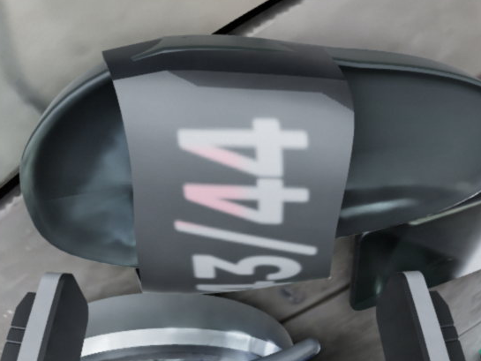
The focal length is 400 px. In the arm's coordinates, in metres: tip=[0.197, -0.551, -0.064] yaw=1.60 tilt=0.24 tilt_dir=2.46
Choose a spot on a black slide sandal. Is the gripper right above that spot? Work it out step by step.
Black slide sandal: pixel (194, 197)
Where the gripper would land: (222, 233)
Offset right in the picture ≈ -0.008 m
Offset up in the picture ≈ 0.012 m
Picture right, in the arm's axes = (cos(yaw), sin(yaw)) = (cos(1.60), sin(1.60)) = (-0.029, 1.000)
Picture up, in the arm's axes = (-sin(yaw), cos(yaw)) = (-1.000, -0.029)
Move = offset right × picture right + offset up × picture up = -0.008 × (-0.029, 1.000) + 0.012 × (-1.000, -0.029) = (-0.012, -0.008) m
New position = tip + move = (0.197, -0.551) + (-0.012, -0.008) = (0.185, -0.559) m
Distance to move = √((-0.012)² + (-0.008)²) = 0.014 m
Lined up (within 0.02 m)? 0.014 < 0.02, so yes
